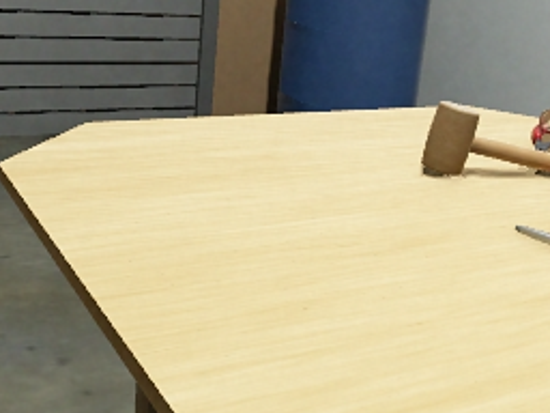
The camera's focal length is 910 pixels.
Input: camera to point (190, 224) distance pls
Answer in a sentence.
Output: Relative to the camera, point (190, 224) sits at a depth of 93.0 centimeters.
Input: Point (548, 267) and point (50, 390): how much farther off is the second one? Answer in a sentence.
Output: The distance from the camera to point (50, 390) minus the distance to point (548, 267) comes out to 114.0 centimeters.
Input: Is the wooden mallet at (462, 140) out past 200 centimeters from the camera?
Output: No
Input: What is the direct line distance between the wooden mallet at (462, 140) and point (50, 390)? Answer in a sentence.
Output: The distance separating the wooden mallet at (462, 140) and point (50, 390) is roughly 125.6 centimeters.
